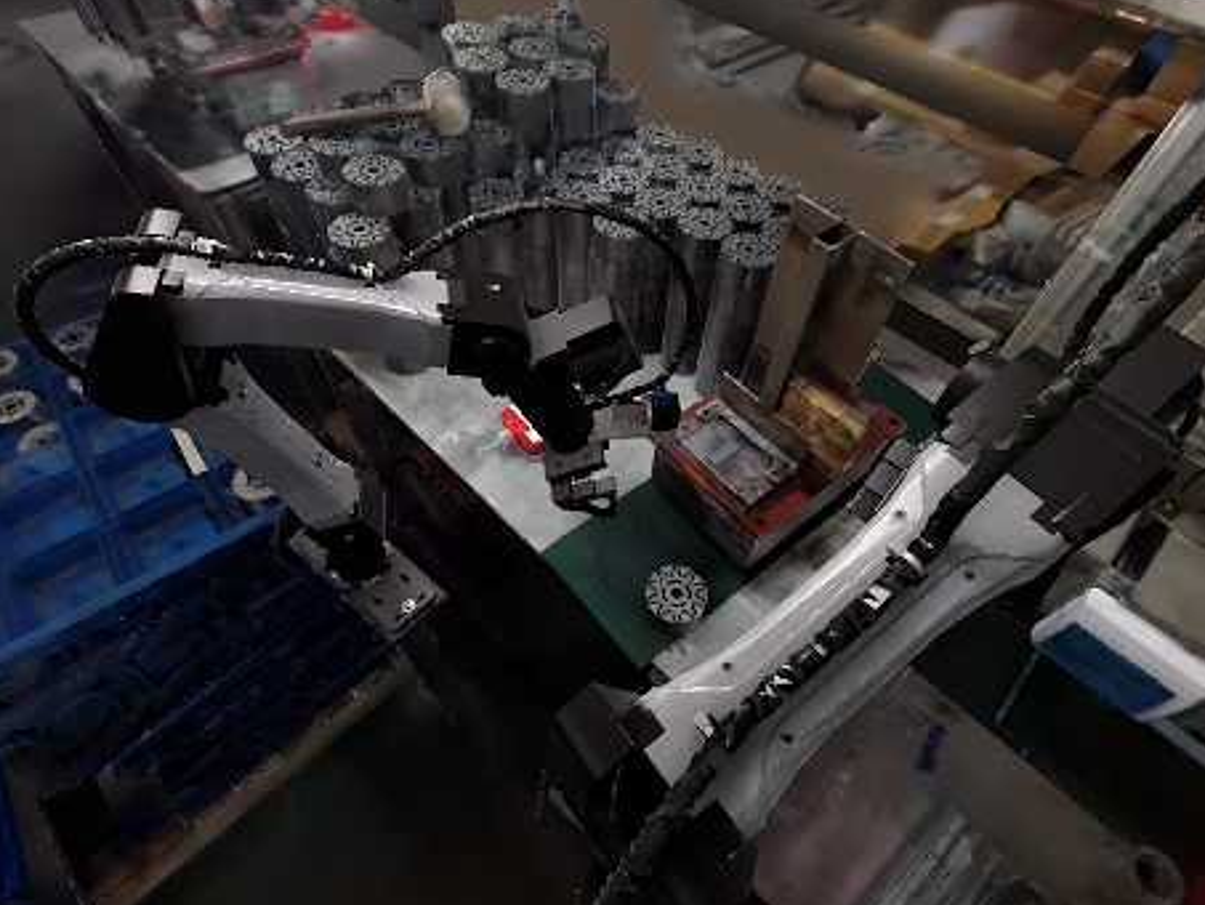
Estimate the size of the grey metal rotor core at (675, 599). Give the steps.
True size ≈ 8.2 cm
Edge pixels: (675, 566), (675, 635)
Apparent size = 635 - 566 = 69 px
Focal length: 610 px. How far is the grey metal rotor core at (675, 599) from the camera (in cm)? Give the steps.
Depth = focal length · true size / apparent size = 610 · 8.2 / 69 = 72.5 cm
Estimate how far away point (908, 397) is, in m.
1.002
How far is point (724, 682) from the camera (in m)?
0.234
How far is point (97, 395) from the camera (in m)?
0.429
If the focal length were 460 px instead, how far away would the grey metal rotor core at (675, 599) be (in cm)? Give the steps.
Depth = focal length · true size / apparent size = 460 · 8.2 / 69 = 54.7 cm
